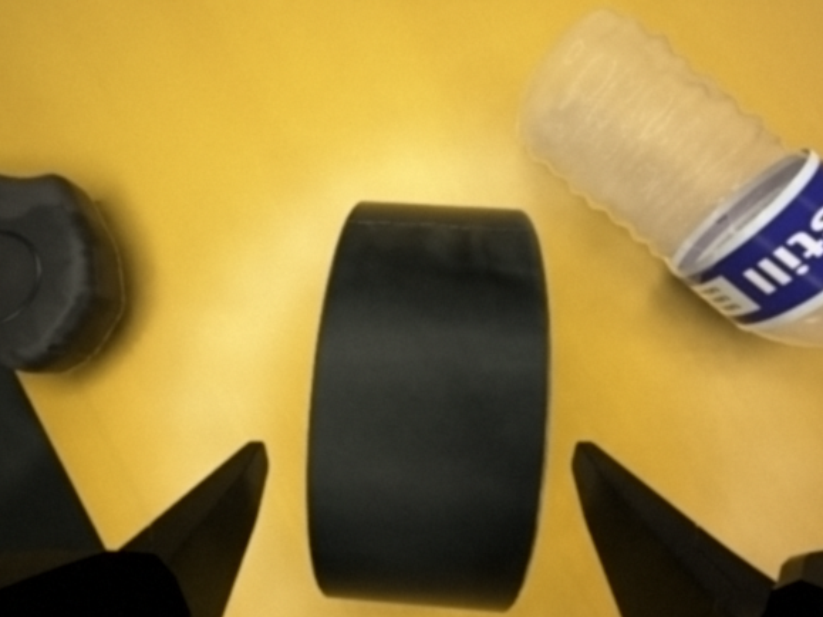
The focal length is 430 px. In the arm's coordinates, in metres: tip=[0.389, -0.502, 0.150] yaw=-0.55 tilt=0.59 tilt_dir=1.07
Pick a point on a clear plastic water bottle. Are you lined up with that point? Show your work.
Clear plastic water bottle: pixel (574, 105)
Where the gripper would land: (421, 429)
Offset right in the image ≈ 0.059 m
Offset up in the image ≈ 0.128 m
Image right, in the arm's axes = (cos(yaw), sin(yaw)) = (cos(-0.55), sin(-0.55)) = (0.853, -0.523)
Image up, in the arm's axes = (-sin(yaw), cos(yaw)) = (0.523, 0.853)
Move = offset right * image right + offset up * image up = 0.059 * (0.853, -0.523) + 0.128 * (0.523, 0.853) = (0.117, 0.078) m
Goal = tip + move = (0.389, -0.502) + (0.117, 0.078) = (0.506, -0.424) m
Distance to move = sqrt(0.117^2 + 0.078^2) = 0.141 m
Lined up (within 0.02 m)? 0.141 >= 0.02, so no
